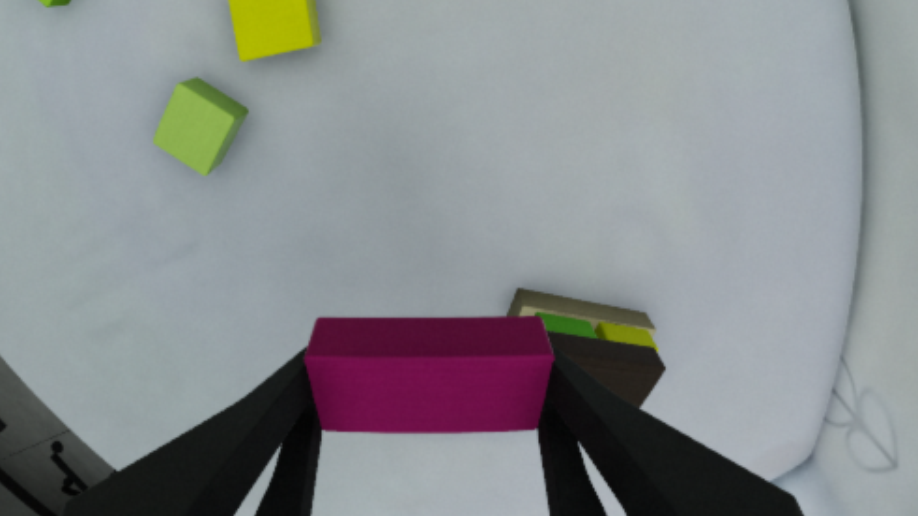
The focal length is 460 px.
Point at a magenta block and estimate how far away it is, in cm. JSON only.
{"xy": [352, 382], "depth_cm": 10.2}
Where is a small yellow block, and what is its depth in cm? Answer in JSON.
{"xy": [272, 27], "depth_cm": 13.8}
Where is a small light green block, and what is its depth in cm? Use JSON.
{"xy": [189, 133], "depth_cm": 15.5}
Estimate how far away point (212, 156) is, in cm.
16.0
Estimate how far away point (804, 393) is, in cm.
25.9
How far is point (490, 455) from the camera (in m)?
0.28
